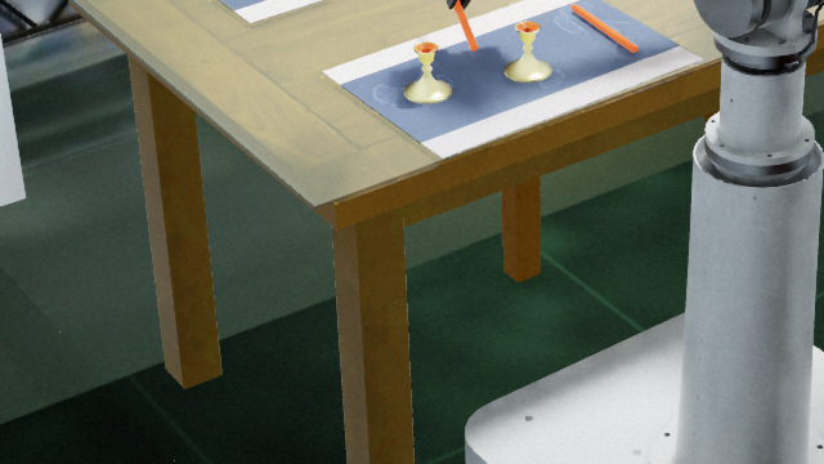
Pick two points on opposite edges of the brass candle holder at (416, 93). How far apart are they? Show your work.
Actual size ≈ 8.7 cm
Opposite edges: (428, 41), (428, 104)
Size in pixels = 104 − 41 = 63 px
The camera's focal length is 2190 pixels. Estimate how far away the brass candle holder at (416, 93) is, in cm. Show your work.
Distance = focal length × actual size / size in pixels = 2190 × 8.7 / 63 = 302.4 cm
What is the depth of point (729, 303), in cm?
277.2
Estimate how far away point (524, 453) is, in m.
3.049
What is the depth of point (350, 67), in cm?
311.1
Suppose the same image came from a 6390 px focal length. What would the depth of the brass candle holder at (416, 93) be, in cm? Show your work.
Distance = focal length × actual size / size in pixels = 6390 × 8.7 / 63 = 882.4 cm
